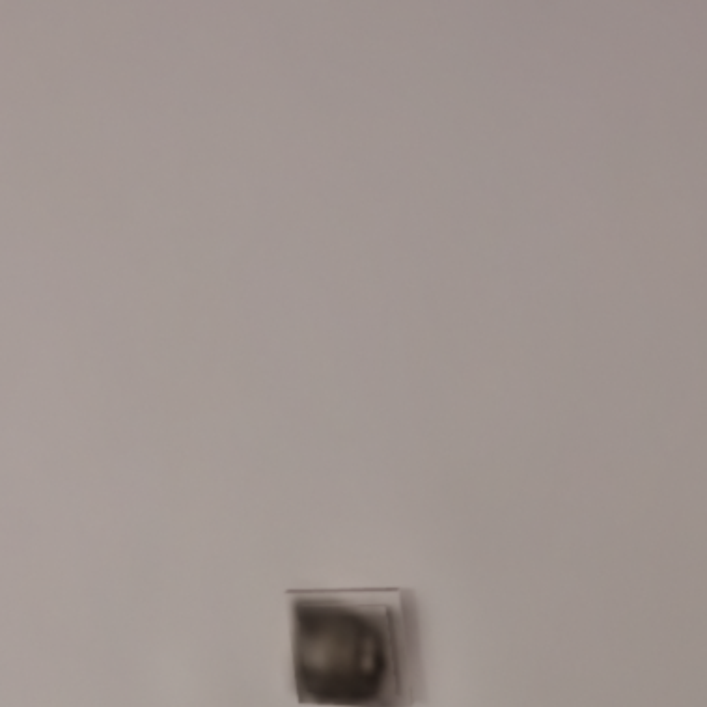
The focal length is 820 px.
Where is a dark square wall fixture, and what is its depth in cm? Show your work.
Location: (366, 665)
Edges: (341, 589), (355, 705)
Span in the image = √((355 − 341)² + (705 − 589)²) = 117 px
Physical span ≈ 8.7 cm
Depth = focal length × physical span / span in the image = 820 × 8.7 / 117 = 61.0 cm
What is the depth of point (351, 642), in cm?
60.4
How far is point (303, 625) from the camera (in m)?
0.615
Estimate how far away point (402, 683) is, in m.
0.597
